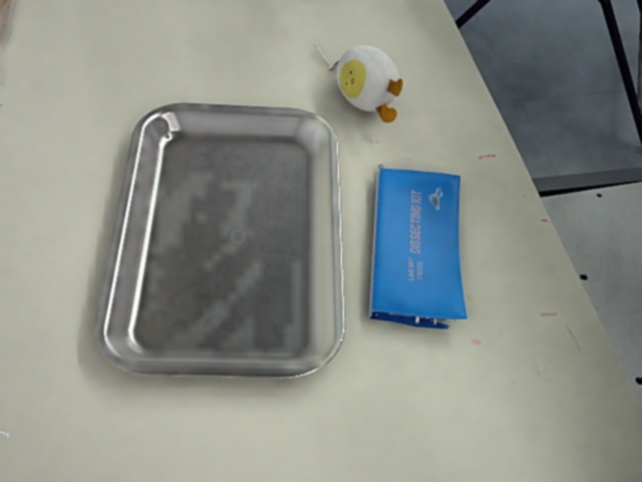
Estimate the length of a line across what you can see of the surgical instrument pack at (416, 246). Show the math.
Real size ≈ 8.7 cm
Edges: (373, 244), (459, 249)
Apparent size = √((459 - 373)² + (249 - 244)²) = 86 px
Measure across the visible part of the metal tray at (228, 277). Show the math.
Real size ≈ 21.1 cm
Edges: (111, 238), (341, 242)
Apparent size = √((341 - 111)² + (242 - 238)²) = 230 px
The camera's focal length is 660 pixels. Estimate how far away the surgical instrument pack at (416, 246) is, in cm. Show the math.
Distance from the camera = focal length · real size / apparent size = 660 · 8.7 / 86 = 66.8 cm
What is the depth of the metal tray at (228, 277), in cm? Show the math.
Distance from the camera = focal length · real size / apparent size = 660 · 21.1 / 230 = 60.5 cm
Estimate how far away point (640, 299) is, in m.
1.092
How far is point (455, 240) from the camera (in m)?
0.654
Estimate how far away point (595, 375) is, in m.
0.593
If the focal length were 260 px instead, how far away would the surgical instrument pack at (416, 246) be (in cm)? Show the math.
Distance from the camera = focal length · real size / apparent size = 260 · 8.7 / 86 = 26.3 cm
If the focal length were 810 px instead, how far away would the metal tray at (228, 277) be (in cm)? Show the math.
Distance from the camera = focal length · real size / apparent size = 810 · 21.1 / 230 = 74.3 cm
